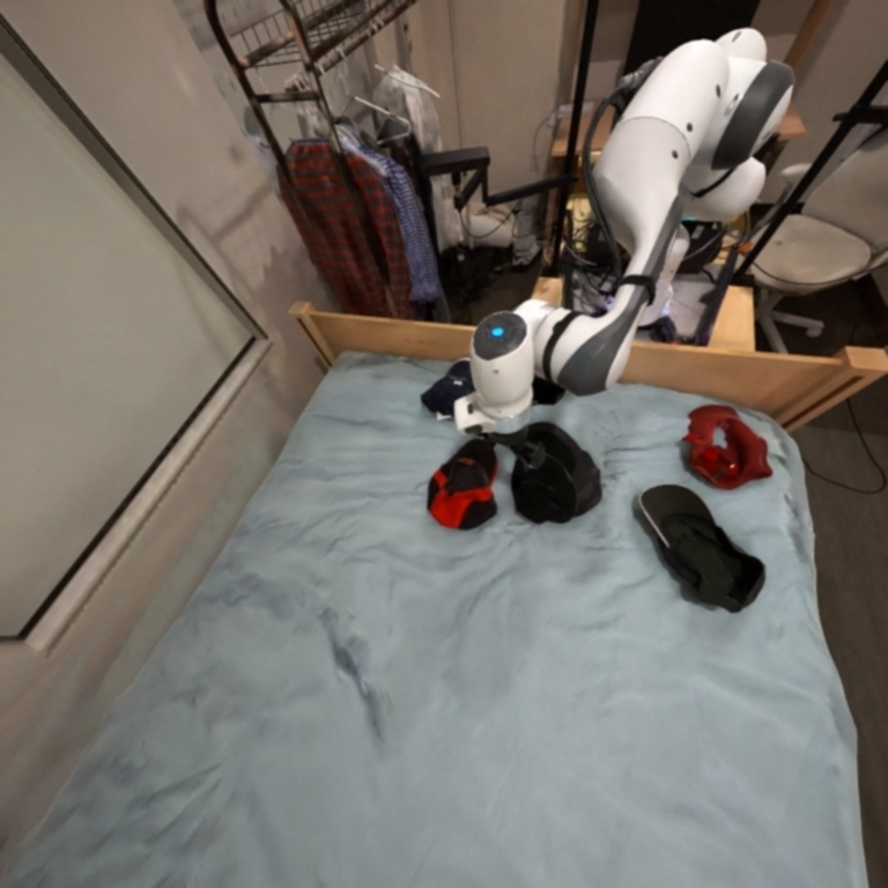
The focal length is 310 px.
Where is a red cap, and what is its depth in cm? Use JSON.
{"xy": [745, 450], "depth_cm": 75.0}
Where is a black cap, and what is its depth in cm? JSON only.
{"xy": [722, 576], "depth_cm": 66.2}
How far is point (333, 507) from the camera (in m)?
0.91
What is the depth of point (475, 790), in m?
0.58
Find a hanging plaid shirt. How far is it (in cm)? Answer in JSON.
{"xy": [334, 211], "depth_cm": 108.1}
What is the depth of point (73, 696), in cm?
98.3
